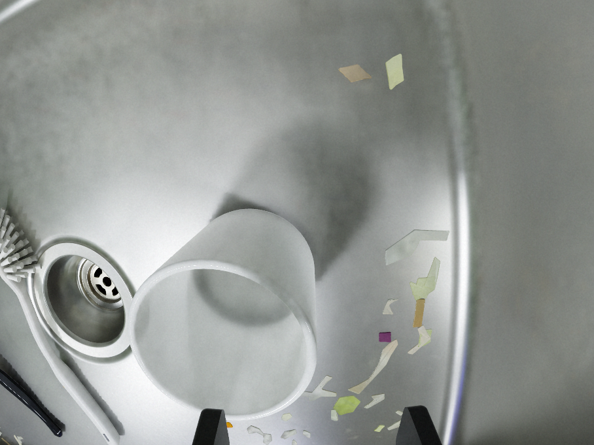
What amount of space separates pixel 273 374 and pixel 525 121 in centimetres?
18.4

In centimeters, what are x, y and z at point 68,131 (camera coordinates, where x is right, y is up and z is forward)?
(-16.8, 6.8, 20.5)

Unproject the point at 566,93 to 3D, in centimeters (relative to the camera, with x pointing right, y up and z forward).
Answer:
(11.2, 5.5, 10.4)

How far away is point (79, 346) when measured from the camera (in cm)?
25.5

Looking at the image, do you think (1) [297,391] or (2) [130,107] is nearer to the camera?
(1) [297,391]

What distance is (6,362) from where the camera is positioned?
25.7 centimetres

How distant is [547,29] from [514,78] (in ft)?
0.126

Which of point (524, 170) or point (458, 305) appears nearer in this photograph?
point (524, 170)

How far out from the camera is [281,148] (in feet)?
0.693

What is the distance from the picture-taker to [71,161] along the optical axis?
8.33 inches

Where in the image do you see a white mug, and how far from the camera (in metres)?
(258,332), 0.216 metres

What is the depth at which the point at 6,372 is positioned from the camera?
0.854 feet

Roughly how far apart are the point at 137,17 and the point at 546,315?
306 millimetres

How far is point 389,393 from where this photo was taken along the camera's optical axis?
25.5 cm

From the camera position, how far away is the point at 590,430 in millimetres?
91

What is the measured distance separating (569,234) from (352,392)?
0.207 metres

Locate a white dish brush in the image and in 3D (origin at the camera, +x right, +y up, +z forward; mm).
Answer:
(5, 245), at (-241, -17, 209)

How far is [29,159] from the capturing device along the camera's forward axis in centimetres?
20.9

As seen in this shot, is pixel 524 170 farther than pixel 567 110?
Yes
